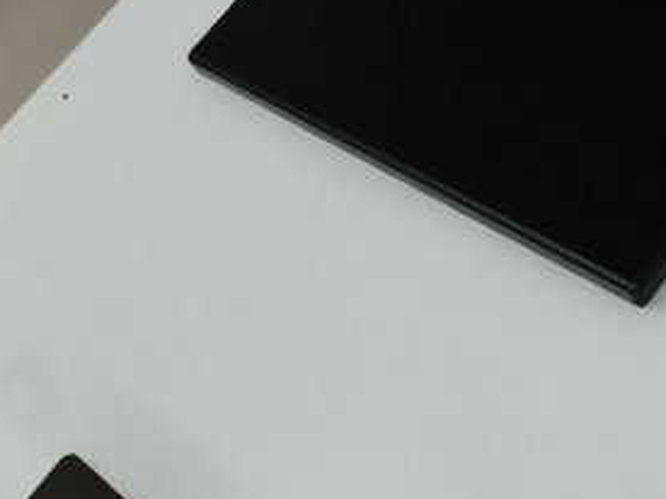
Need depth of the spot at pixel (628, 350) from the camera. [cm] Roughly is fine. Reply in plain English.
Somewhere near 65 centimeters.

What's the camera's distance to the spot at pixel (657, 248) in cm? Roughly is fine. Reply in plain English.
About 64 centimeters.

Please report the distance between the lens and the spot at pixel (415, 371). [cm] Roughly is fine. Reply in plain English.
It's 70 centimeters away.

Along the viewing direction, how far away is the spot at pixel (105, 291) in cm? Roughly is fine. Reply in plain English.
Its depth is about 83 centimeters.

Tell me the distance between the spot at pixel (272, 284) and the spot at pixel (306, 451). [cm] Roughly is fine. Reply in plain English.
The distance is about 11 centimeters.

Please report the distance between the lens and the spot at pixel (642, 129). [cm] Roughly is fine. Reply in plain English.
The spot at pixel (642, 129) sits about 68 centimeters away.

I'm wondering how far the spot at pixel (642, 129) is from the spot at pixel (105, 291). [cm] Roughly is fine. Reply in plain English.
Looks like 35 centimeters.

